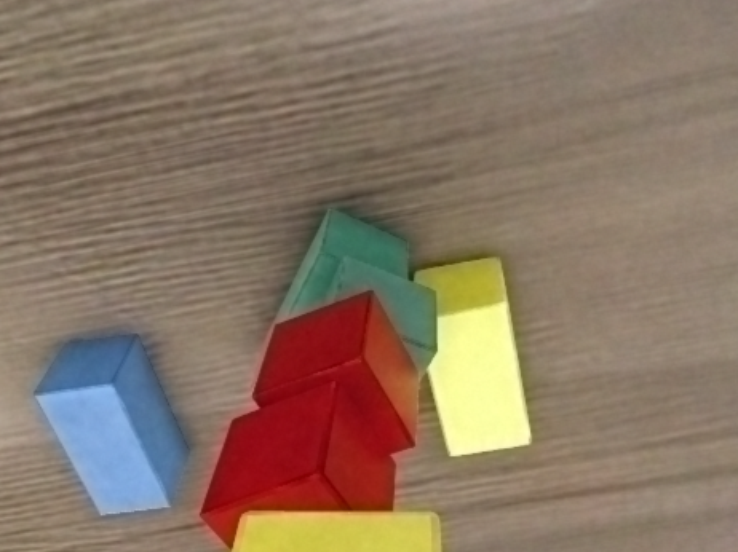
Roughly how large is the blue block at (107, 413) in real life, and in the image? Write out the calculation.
True size: about 6.7 cm
Endpoints: (75, 341), (149, 508)
Size in pixels = sqrt((149 - 75)^2 + (508 - 341)^2) = 183 px
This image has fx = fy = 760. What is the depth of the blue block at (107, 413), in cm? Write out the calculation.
Distance from the camera = focal length * true size / size in pixels = 760 * 6.7 / 183 = 27.8 cm
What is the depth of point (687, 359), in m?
0.275
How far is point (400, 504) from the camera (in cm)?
31.9
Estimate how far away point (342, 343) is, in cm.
17.4
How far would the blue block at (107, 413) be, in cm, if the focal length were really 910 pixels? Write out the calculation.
Distance from the camera = focal length * true size / size in pixels = 910 * 6.7 / 183 = 33.3 cm
